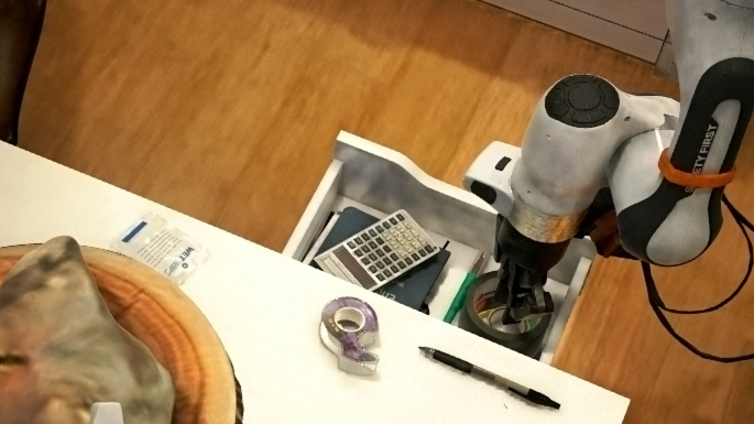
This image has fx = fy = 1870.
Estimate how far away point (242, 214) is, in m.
2.792
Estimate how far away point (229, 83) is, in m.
2.944
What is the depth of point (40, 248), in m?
1.654
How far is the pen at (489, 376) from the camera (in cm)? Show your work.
Actual size ≈ 14.4 cm
Edges: (418, 346), (559, 407)
Size in the image = √((559 - 418)² + (407 - 346)²) = 154 px
Distance from the camera = focal length · actual size / size in the image = 1870 · 14.4 / 154 = 174.9 cm
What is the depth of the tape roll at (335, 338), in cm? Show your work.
Actual size ≈ 7.6 cm
Edges: (349, 296), (349, 374)
Size in the image = 374 - 296 = 78 px
Distance from the camera = focal length · actual size / size in the image = 1870 · 7.6 / 78 = 182.2 cm
